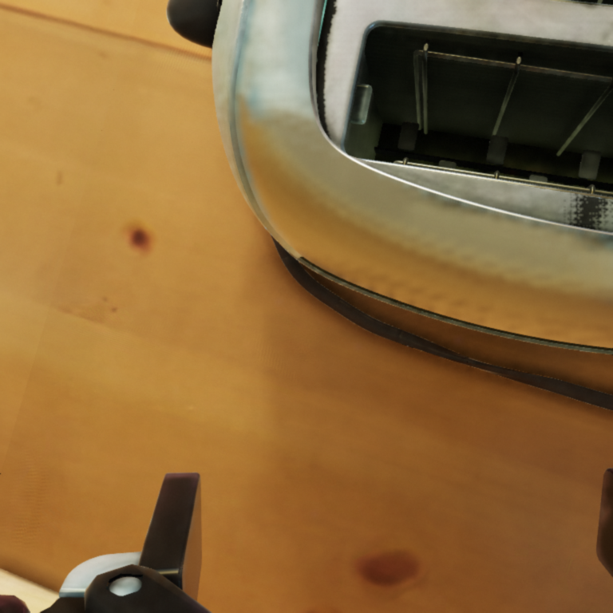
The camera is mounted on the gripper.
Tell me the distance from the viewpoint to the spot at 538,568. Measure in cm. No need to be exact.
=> The spot at 538,568 sits about 37cm away.
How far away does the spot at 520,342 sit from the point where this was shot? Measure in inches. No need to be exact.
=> 15in or so.
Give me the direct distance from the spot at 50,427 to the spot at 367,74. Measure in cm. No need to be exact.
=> Straight line: 27cm.
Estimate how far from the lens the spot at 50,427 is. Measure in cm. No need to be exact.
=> Roughly 42cm.
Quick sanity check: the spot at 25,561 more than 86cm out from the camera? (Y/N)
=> N
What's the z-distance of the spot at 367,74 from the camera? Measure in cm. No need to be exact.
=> Its depth is about 25cm.
